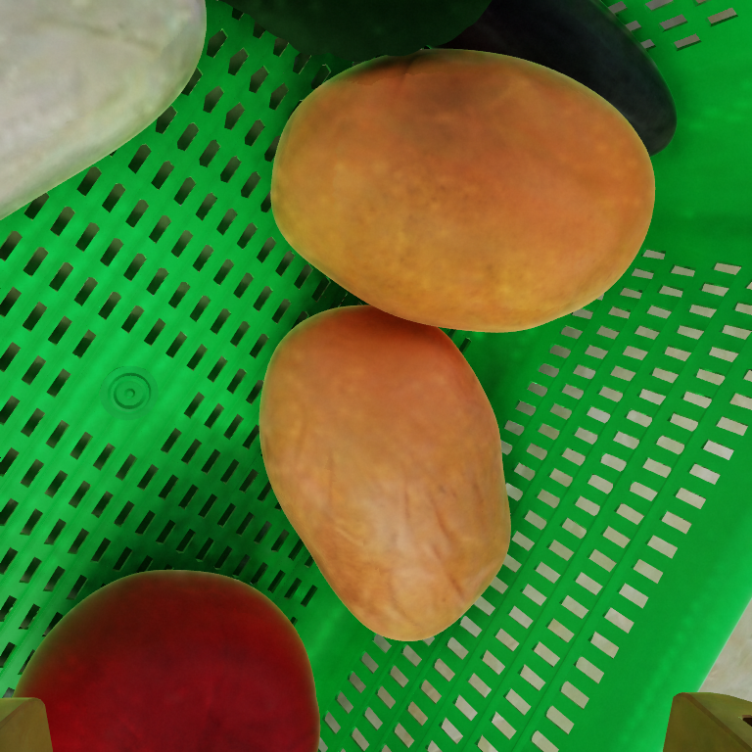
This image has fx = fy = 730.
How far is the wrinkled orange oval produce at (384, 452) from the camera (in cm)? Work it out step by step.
Real size ≈ 8.6 cm
Edges: (305, 319), (474, 601)
Size in the image = √((474 - 305)² + (601 - 319)²) = 329 px
Distance from the camera = focal length × real size / size in the image = 730 × 8.6 / 329 = 19.1 cm
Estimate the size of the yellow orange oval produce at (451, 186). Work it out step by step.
Real size ≈ 8.8 cm
Edges: (274, 157), (651, 220)
Size in the image = √((651 - 274)² + (220 - 157)²) = 382 px
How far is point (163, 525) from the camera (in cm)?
20.7
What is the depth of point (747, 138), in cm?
20.9
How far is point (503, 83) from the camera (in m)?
0.154
